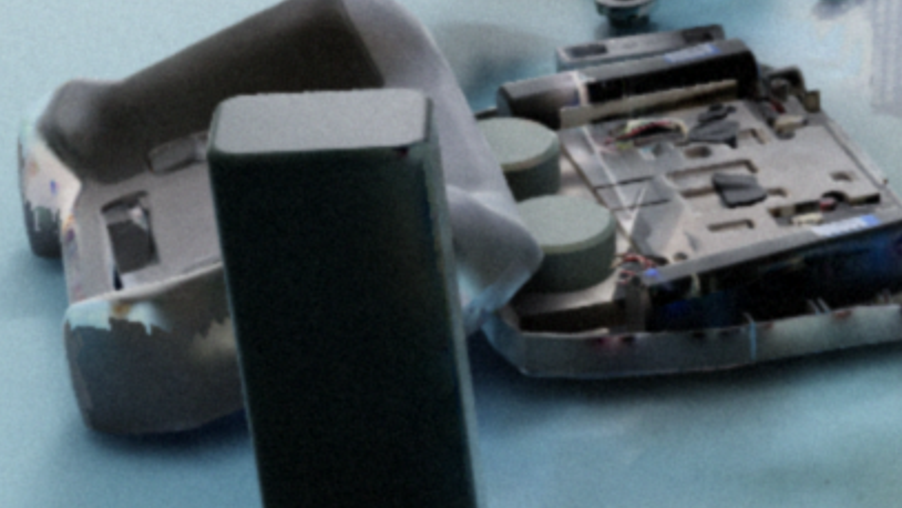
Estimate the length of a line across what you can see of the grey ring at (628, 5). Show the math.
True span ≈ 2.0 cm
Edge pixels: (594, 5), (660, 5)
Apparent span = 660 − 594 = 66 px
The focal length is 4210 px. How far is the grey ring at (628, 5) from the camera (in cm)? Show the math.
Distance = focal length × true span / apparent span = 4210 × 2.0 / 66 = 127.6 cm
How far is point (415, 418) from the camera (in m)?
0.94
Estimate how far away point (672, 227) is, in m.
1.09
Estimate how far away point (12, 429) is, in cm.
107.3
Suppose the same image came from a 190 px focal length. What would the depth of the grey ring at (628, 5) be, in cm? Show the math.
Distance = focal length × true span / apparent span = 190 × 2.0 / 66 = 5.8 cm
